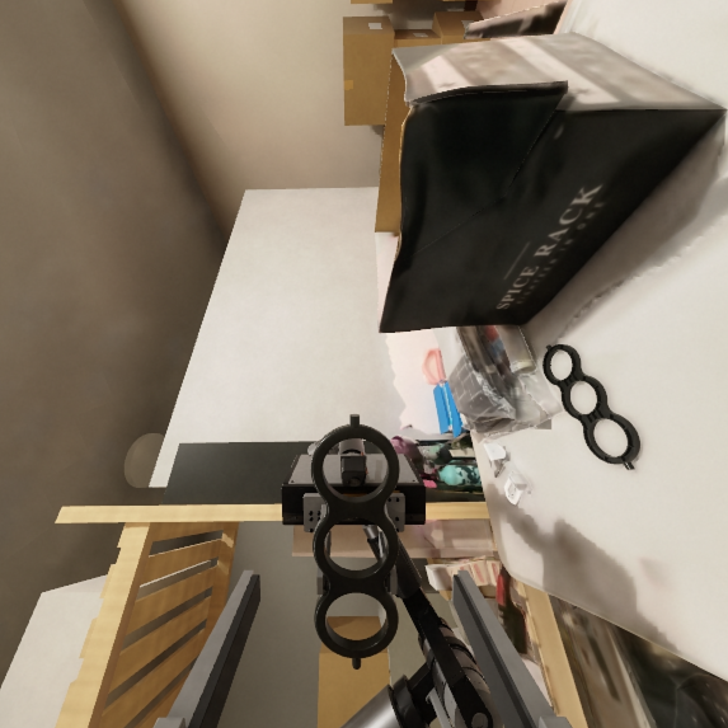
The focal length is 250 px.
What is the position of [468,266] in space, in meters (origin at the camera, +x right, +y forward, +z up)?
(0.136, 0.355, 0.126)

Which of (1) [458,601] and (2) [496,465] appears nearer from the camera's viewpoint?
(1) [458,601]

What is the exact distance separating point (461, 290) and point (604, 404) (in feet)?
0.730

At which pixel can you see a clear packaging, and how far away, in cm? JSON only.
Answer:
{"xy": [517, 358], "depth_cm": 44.6}

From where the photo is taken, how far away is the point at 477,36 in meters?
0.389

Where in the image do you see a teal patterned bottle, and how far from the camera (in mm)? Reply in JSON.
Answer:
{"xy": [456, 473], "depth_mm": 844}

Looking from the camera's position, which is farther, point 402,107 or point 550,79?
point 402,107

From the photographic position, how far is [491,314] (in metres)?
0.444

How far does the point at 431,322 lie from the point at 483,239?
14.1 centimetres

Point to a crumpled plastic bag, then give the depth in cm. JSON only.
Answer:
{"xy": [492, 390], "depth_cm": 44.5}

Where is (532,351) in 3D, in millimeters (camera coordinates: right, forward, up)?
(281, 450, 16)

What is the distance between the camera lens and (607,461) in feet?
1.039

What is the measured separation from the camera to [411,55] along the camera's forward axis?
352 millimetres

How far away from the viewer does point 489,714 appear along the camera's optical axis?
28.9cm

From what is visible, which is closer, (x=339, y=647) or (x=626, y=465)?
(x=339, y=647)

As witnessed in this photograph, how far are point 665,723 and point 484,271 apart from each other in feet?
3.757

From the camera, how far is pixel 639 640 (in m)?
0.703

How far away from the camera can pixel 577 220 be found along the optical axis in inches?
12.06

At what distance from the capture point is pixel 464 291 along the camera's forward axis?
39.0cm

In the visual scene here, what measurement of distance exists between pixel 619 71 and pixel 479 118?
0.726 ft

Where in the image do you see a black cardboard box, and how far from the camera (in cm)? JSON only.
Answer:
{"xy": [516, 159], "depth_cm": 24.6}
